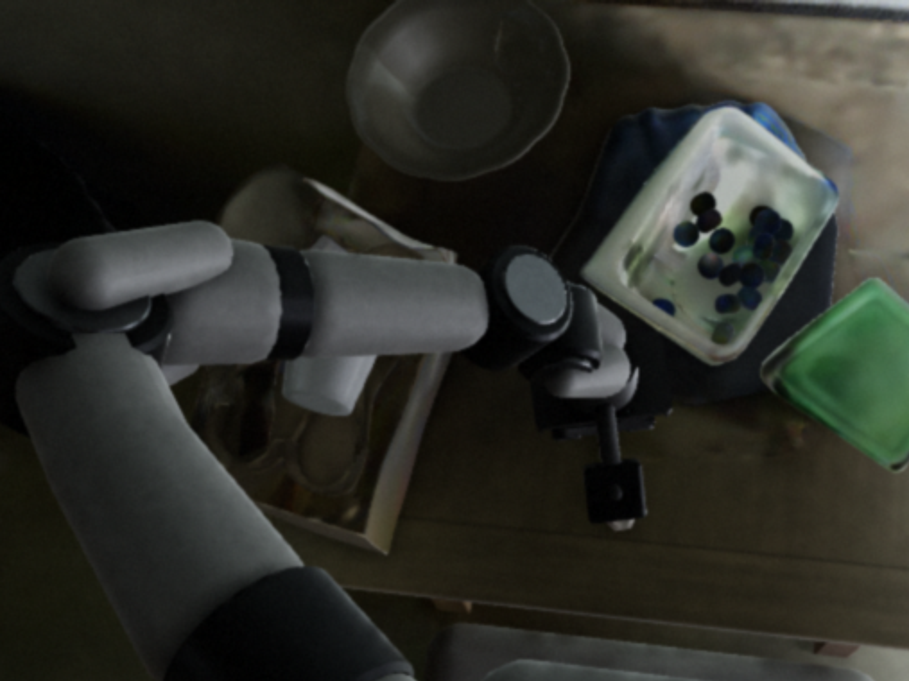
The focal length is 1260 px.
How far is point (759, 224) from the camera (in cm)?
110.8
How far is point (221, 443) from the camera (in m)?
1.100
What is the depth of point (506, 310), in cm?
75.8
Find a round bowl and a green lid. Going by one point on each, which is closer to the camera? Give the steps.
Round bowl: pixel (470, 79), depth ≈ 119.9 cm
Green lid: pixel (850, 370), depth ≈ 102.3 cm
Depths: 102.3 < 119.9
Closer: green lid
